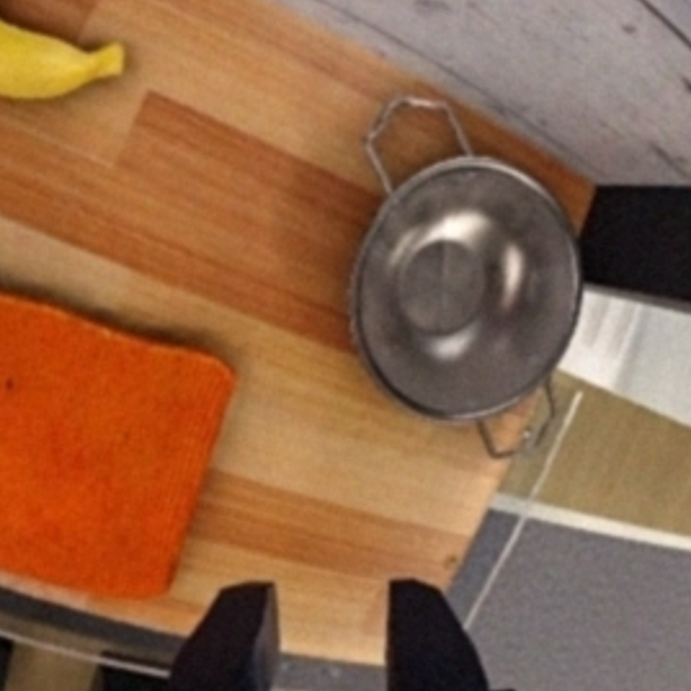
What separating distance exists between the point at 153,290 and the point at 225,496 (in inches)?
3.33

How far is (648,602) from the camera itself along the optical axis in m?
1.28

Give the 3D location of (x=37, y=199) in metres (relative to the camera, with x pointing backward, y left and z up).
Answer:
(-0.197, 0.105, 0.048)

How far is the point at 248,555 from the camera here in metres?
0.25

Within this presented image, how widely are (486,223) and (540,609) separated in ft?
3.68

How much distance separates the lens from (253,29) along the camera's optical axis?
0.21 metres

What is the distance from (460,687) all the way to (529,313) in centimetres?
18.0

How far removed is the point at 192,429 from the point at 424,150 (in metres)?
0.14

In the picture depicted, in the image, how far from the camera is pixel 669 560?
4.177 feet

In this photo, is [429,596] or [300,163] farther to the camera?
[300,163]

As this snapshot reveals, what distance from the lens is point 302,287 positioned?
235 mm

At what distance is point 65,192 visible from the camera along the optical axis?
20.0 centimetres

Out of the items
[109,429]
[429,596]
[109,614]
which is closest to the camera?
[429,596]

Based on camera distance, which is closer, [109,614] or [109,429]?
[109,429]

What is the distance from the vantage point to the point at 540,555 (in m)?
1.12

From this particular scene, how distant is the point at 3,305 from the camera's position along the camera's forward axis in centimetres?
19.1

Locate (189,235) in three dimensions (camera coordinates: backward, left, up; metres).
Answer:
(-0.218, 0.054, 0.038)
